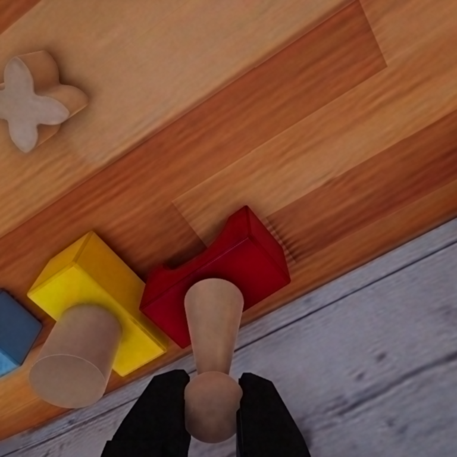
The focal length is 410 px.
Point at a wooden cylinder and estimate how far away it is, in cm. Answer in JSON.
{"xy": [72, 372], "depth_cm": 15.3}
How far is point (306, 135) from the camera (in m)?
0.174
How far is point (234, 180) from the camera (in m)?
0.182
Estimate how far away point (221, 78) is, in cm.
16.2
